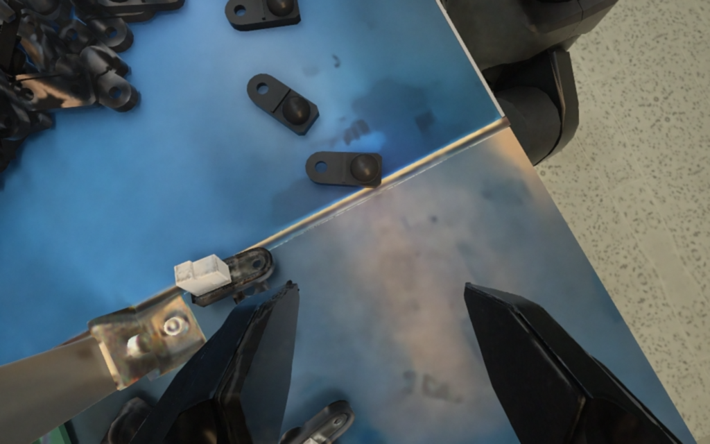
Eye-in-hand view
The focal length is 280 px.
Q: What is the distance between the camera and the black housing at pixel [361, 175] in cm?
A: 15.2 centimetres.
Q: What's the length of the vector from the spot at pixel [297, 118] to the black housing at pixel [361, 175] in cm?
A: 4.8 centimetres.
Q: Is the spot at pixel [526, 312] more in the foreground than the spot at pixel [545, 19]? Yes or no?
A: Yes.
